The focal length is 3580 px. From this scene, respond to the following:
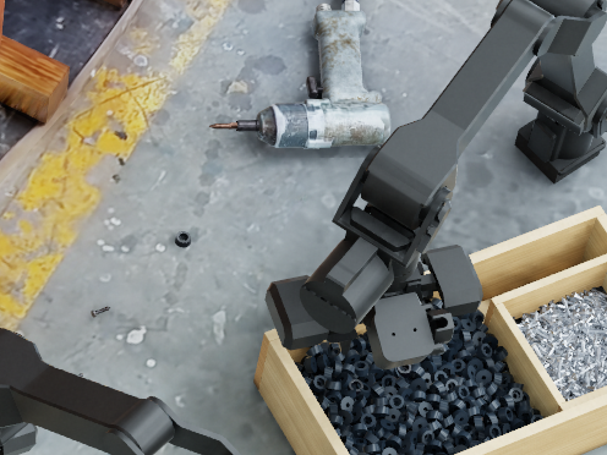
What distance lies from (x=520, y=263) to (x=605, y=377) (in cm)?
13.9

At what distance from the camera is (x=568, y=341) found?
3.340 metres

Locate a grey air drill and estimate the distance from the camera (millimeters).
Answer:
[343, 85], 3493 millimeters

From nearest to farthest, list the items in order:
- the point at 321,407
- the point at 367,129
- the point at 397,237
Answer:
the point at 397,237
the point at 321,407
the point at 367,129

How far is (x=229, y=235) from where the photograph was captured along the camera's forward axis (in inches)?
134.54

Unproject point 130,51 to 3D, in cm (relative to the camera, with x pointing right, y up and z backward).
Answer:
(-17.1, 17.3, -352.6)

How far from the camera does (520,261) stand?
11.075 ft

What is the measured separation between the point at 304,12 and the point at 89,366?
0.479 meters

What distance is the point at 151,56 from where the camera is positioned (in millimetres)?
3526

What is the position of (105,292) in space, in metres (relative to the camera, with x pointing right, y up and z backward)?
(-0.186, -0.061, -3.362)

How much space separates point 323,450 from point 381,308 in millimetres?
182

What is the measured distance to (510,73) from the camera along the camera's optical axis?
3.052 m

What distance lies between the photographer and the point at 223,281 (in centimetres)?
338.6

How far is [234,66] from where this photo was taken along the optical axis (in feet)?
11.591

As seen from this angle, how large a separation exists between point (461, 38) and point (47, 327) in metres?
0.552

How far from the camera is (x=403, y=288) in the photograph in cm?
310.9

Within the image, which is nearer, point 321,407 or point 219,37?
point 321,407

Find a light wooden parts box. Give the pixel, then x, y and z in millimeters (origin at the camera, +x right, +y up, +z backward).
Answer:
[313,450], at (9, -202, -3243)

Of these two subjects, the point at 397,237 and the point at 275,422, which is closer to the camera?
the point at 397,237
